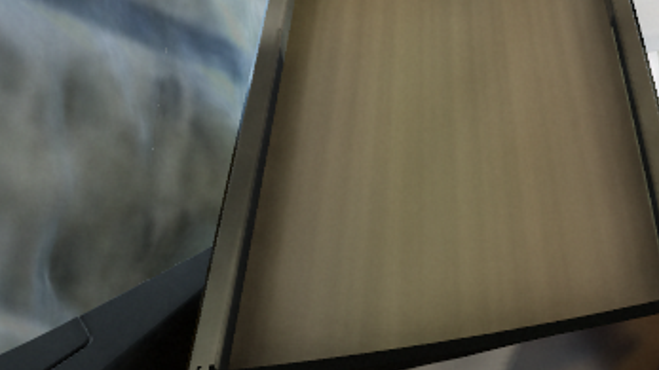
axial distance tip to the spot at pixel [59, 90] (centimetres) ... 5.6
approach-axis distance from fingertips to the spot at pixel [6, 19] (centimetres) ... 5.0
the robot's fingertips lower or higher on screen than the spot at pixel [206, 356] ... higher
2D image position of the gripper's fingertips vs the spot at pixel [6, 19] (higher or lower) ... lower
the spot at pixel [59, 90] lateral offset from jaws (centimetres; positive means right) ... -8.0
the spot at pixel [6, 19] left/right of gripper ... left
